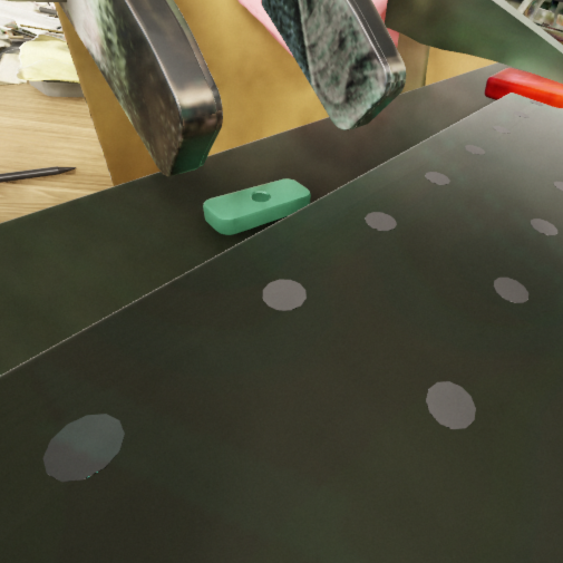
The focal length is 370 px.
Work out how far the spot at pixel 476,60 is from the camera's viewpoint. I need it in cm. Just the number.
39.3

Work out how far the spot at pixel 317,79 is from the camera's viewpoint. I need it in cm. Just the number.
8.4

Work out how far the spot at pixel 125,147 is from the camera's viewpoint. I need it in cm. Just the number.
39.9

Work out how far the green block at pixel 260,211 is from the camera's viewpoint. I need it in cm. Just the number.
8.1

Work out how far the spot at pixel 303,161 is from the camera's viewpoint. I need it in cm. Just the number.
10.6

